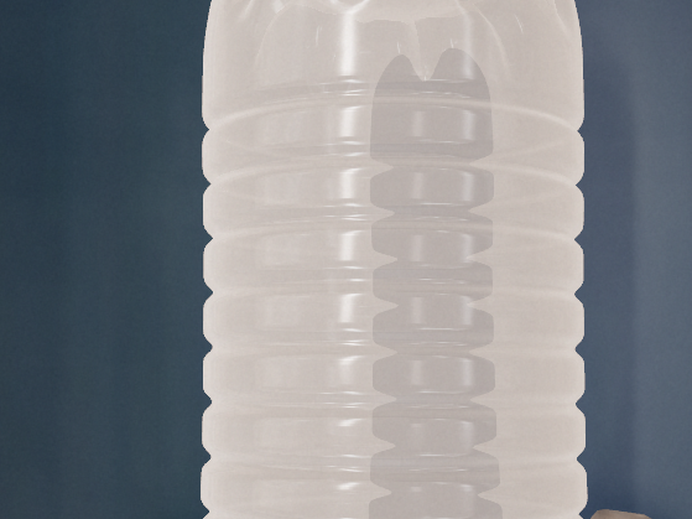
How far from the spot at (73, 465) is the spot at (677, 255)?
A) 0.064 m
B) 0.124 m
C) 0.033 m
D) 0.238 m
B) 0.124 m
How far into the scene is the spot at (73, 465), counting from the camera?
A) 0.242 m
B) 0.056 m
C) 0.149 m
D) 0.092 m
A) 0.242 m
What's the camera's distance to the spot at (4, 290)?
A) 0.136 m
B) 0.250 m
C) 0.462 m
B) 0.250 m
